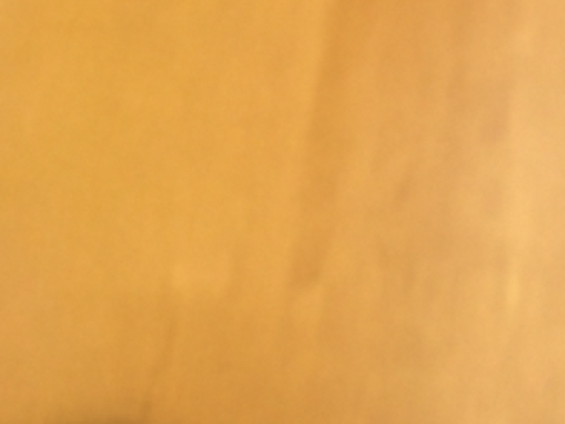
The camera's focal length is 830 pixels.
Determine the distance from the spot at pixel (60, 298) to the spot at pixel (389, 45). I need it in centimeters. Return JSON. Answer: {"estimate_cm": 5.7}
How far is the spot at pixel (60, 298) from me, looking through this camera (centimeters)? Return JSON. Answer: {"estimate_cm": 11.1}
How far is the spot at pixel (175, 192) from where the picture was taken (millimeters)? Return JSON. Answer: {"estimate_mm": 114}
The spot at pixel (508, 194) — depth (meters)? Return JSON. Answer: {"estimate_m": 0.115}
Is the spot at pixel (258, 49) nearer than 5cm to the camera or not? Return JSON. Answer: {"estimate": false}
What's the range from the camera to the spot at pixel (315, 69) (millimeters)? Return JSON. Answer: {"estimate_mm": 117}
